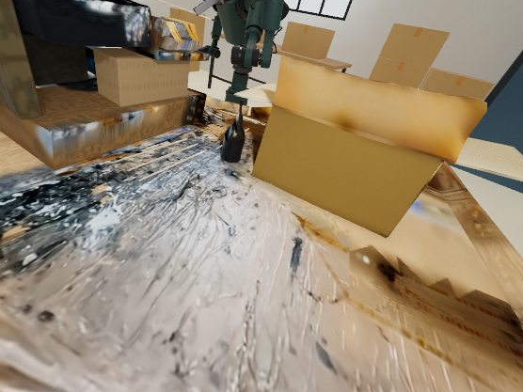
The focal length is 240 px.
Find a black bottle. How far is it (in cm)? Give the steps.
Location: (230, 145)
Opposite edges: (229, 162), (237, 123)
Span in the image = sqrt((237 - 229)**2 + (162 - 123)**2) = 40 px
Physical span ~ 9.6 cm
Distance = focal length * physical span / span in the image = 240 * 9.6 / 40 = 57.6 cm
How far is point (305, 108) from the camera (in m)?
0.420
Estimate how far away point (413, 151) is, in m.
0.375
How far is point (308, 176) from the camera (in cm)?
46.9
